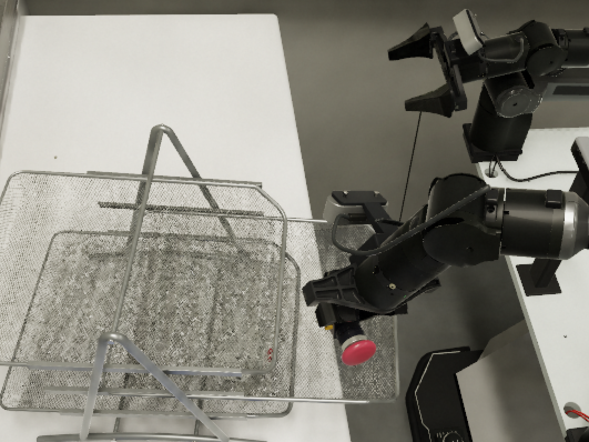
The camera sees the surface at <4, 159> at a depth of 1.17 m.
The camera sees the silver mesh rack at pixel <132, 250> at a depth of 0.71 m.
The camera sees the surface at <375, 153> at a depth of 1.87 m.
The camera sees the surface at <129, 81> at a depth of 1.30 m.
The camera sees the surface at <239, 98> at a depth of 1.28 m.
